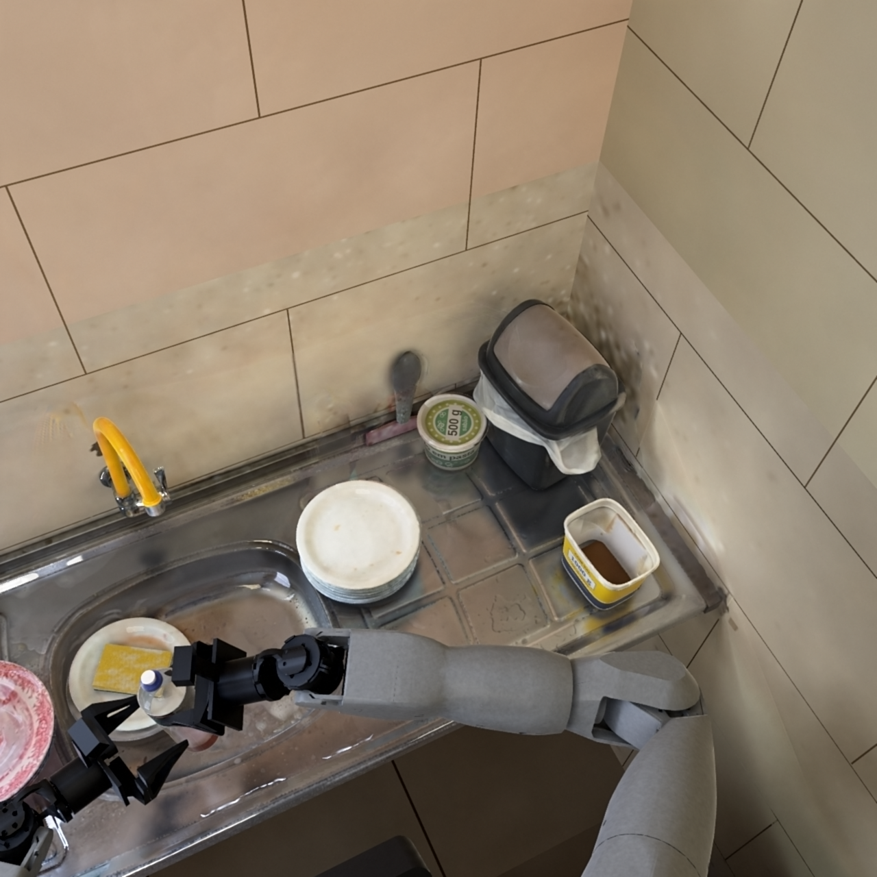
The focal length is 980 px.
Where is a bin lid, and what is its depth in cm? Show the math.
Location: (545, 367)
Endpoints: (499, 324), (597, 421)
Span in the image = √((597 − 499)² + (421 − 324)²) = 138 px
True span ≈ 22.7 cm
Distance = focal length × true span / span in the image = 980 × 22.7 / 138 = 161.2 cm
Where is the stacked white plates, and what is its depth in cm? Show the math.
Location: (344, 540)
Endpoints: (296, 534), (420, 534)
Span in the image = 420 − 296 = 124 px
True span ≈ 19.6 cm
Distance = focal length × true span / span in the image = 980 × 19.6 / 124 = 154.9 cm
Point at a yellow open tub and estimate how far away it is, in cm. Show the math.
Location: (617, 529)
Endpoints: (574, 511), (635, 592)
Span in the image = √((635 − 574)² + (592 − 511)²) = 101 px
True span ≈ 16.5 cm
Distance = focal length × true span / span in the image = 980 × 16.5 / 101 = 160.1 cm
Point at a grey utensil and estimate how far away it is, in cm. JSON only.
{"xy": [403, 390], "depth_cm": 173.0}
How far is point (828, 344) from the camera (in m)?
1.182
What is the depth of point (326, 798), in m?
2.344
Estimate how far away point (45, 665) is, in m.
1.551
